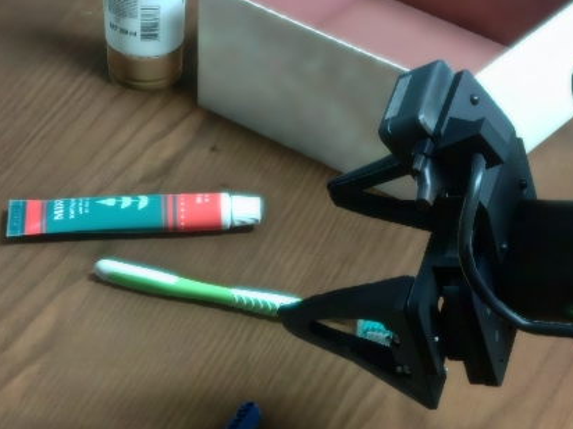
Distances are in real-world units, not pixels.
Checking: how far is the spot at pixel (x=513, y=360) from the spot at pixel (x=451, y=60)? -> 0.30 m
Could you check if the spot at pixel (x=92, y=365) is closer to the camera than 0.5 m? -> No
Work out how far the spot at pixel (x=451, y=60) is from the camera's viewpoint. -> 1.39 m
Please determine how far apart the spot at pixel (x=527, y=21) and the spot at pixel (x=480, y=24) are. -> 0.04 m
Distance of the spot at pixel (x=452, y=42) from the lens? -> 1.41 m
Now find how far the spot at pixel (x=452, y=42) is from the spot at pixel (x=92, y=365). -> 0.40 m
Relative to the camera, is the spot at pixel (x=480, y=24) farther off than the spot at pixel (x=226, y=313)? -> Yes
